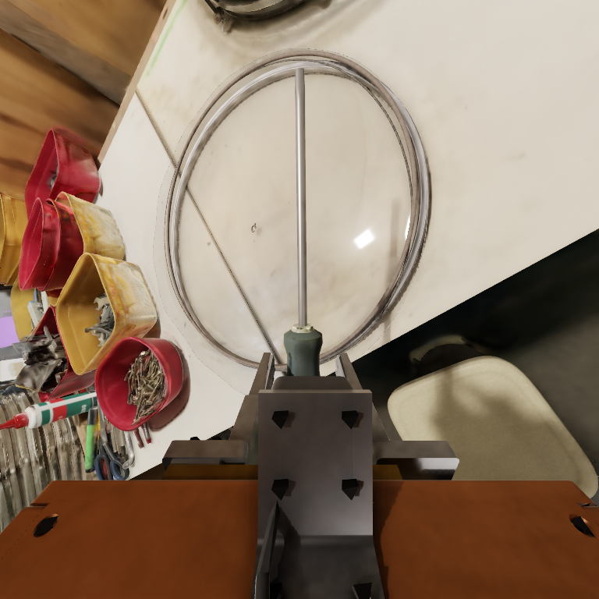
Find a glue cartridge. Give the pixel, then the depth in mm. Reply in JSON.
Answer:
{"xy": [54, 411], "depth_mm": 506}

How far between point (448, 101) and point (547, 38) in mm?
70

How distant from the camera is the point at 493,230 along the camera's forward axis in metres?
0.20

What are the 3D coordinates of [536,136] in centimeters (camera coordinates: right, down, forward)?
(19.4, -13.3, 18.7)

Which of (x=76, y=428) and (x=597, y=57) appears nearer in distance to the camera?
(x=597, y=57)

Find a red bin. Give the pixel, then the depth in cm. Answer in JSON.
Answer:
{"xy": [112, 407], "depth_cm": 45.4}

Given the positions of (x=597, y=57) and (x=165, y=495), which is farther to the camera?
(x=597, y=57)

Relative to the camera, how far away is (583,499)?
63mm

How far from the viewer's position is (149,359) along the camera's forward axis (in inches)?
17.22

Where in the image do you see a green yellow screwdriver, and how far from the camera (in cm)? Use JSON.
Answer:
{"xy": [305, 341], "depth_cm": 13.7}

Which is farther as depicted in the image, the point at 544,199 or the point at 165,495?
the point at 544,199

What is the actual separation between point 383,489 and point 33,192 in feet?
3.08

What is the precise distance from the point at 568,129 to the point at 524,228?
7.7 centimetres

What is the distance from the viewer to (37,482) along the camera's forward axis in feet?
1.75

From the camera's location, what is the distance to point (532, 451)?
0.46 meters

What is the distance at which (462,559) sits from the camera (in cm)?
5.2

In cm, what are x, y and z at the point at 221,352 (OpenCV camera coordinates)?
(-11.9, 8.1, 35.0)

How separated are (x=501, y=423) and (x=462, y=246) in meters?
0.49

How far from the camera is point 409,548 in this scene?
5.4cm

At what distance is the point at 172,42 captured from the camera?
400mm
